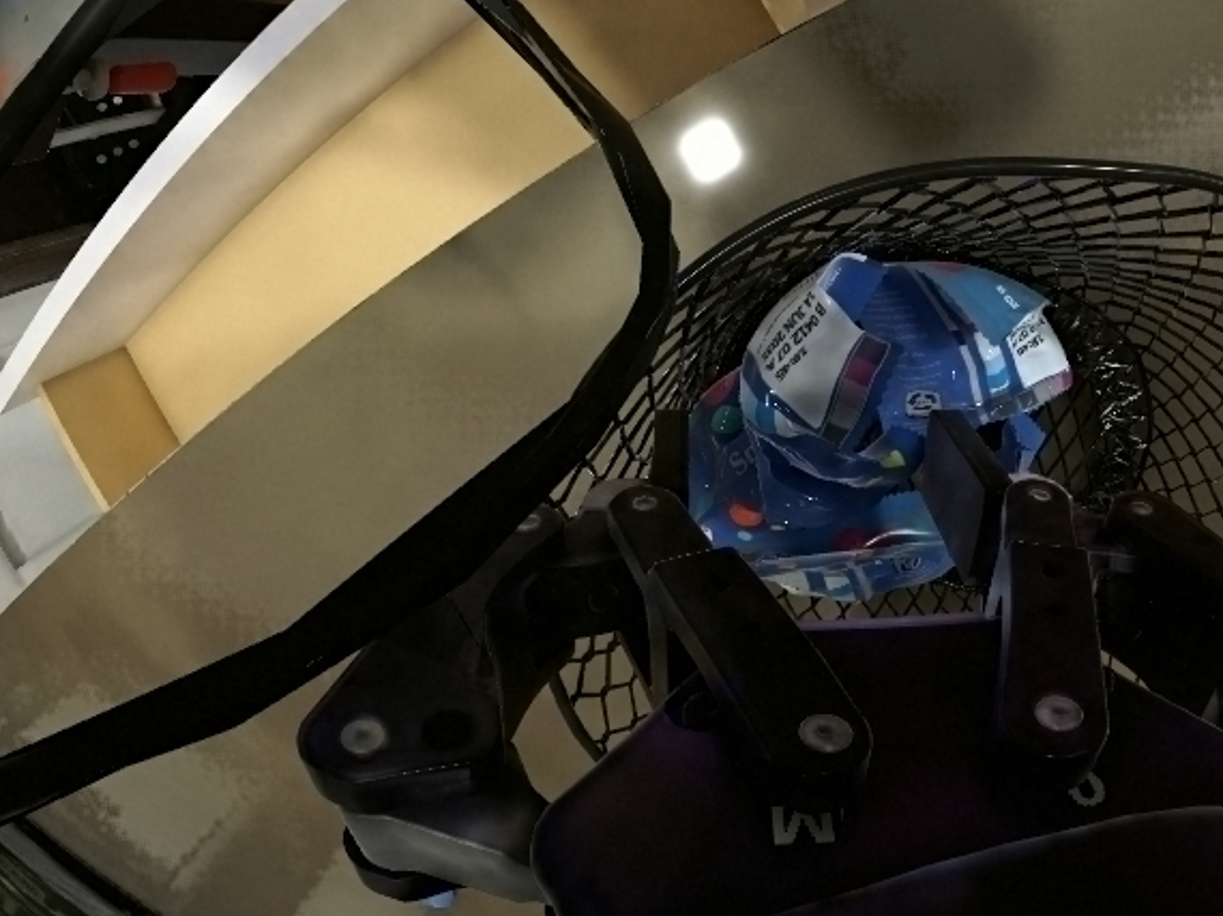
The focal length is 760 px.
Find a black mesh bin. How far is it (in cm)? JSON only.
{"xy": [706, 269], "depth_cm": 11.9}
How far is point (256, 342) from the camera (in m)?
0.470
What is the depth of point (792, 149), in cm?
21.4
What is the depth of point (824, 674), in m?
0.076
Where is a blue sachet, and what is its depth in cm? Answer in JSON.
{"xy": [835, 378], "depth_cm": 14.6}
